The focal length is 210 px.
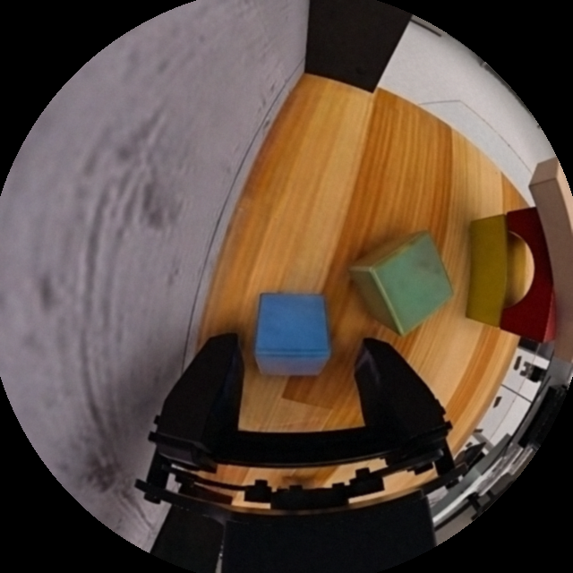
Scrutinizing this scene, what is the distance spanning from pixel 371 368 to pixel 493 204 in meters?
0.15

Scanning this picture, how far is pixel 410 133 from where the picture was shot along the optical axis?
0.08 meters

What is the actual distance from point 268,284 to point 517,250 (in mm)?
139

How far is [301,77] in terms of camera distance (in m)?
0.08

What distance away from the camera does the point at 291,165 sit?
8.8 cm

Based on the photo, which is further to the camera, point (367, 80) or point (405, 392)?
point (367, 80)

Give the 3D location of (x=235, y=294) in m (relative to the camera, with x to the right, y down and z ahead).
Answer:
(-0.024, 0.004, 0.094)

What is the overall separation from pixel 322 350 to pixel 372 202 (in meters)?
0.07

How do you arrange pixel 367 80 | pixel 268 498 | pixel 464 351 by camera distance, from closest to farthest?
pixel 268 498 < pixel 367 80 < pixel 464 351

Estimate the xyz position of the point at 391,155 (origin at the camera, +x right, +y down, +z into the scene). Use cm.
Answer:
(5.7, -7.1, 8.6)

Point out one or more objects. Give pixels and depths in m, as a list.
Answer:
- green block (394, 281): 0.063 m
- yellow block (490, 293): 0.073 m
- blue block (288, 333): 0.079 m
- red arch (515, 316): 0.053 m

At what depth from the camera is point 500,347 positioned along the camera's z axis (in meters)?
0.10

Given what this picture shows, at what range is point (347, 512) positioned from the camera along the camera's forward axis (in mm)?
14

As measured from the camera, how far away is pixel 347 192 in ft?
0.29

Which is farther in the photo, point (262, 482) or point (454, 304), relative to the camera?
point (454, 304)

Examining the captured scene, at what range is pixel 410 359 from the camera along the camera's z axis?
0.10m

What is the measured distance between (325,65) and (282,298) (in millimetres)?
139

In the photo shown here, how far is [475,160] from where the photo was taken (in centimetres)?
8.3
